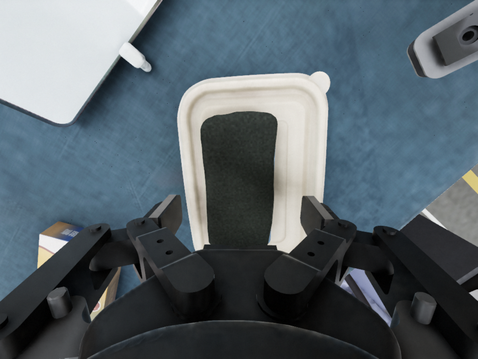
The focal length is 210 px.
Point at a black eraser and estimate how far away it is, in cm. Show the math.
Location: (235, 223)
Edges: (205, 179), (274, 179)
Span in the image = 274 - 205 = 69 px
Actual span ~ 5.4 cm
Depth = focal length * actual span / span in the image = 210 * 5.4 / 69 = 16.4 cm
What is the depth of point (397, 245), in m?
0.087
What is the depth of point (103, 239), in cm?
9.5
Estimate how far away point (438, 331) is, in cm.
6.0
